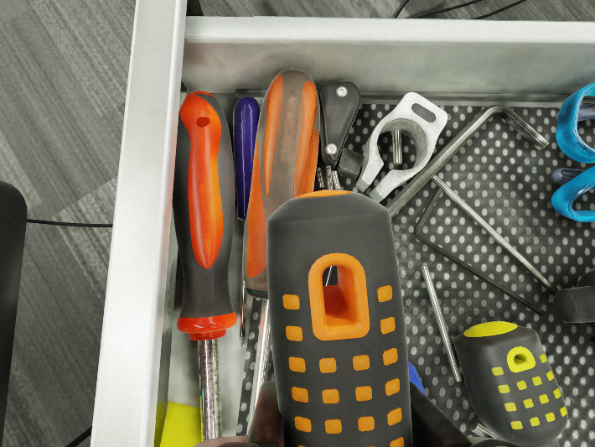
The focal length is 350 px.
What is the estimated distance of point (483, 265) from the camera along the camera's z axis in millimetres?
173

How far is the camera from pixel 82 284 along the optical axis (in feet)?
2.963

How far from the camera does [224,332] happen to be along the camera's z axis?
6.07 inches

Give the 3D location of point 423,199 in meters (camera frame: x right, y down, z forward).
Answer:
(0.064, -0.012, 0.177)

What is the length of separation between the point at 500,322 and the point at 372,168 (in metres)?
0.088

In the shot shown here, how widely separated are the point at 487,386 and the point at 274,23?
17.1 cm

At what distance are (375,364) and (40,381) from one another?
1.099 m

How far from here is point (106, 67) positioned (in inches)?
39.07

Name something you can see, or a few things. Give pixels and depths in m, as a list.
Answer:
- blue handled scissors (576, 148): 0.157 m
- large hex key (536, 141): 0.177 m

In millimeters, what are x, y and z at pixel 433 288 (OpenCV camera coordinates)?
(66, 31, 168)

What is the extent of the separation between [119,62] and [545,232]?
114.6 centimetres

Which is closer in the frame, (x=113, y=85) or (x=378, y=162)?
(x=378, y=162)

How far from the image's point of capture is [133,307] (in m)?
0.114

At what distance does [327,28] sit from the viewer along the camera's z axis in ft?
0.466

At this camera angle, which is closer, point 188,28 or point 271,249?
point 271,249

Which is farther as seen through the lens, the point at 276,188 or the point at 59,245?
the point at 59,245

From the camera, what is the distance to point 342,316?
7.2cm

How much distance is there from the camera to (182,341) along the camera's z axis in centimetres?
16.8
